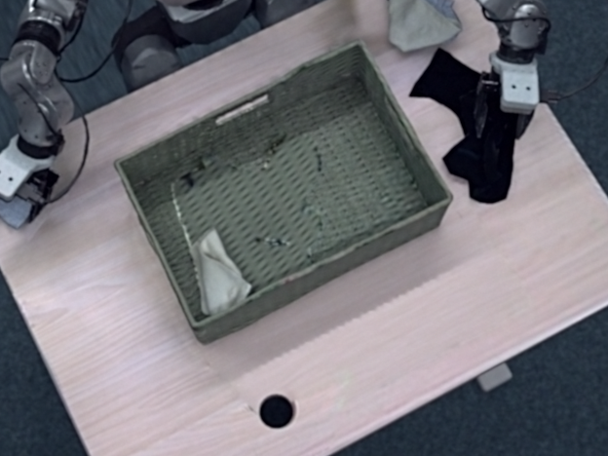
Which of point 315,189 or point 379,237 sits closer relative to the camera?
point 379,237

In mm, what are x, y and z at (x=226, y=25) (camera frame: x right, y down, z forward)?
(-119, -310, 1937)

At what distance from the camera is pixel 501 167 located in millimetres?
1807

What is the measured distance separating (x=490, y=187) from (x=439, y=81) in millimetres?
176

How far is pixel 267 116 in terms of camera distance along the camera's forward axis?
71.95 inches

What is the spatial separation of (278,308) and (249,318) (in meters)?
0.044

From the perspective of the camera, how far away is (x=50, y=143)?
1.676m

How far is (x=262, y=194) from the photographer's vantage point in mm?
1800

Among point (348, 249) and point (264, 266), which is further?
point (264, 266)

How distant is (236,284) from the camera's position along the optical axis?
67.94 inches

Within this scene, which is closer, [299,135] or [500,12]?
[500,12]

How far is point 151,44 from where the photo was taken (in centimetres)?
192.6

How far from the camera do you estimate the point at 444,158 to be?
180.7 cm

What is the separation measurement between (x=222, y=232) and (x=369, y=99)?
0.949 feet

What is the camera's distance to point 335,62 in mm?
1768

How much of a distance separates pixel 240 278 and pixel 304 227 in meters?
0.128

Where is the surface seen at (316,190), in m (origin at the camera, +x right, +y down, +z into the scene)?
(0.017, -0.053, 1.800)

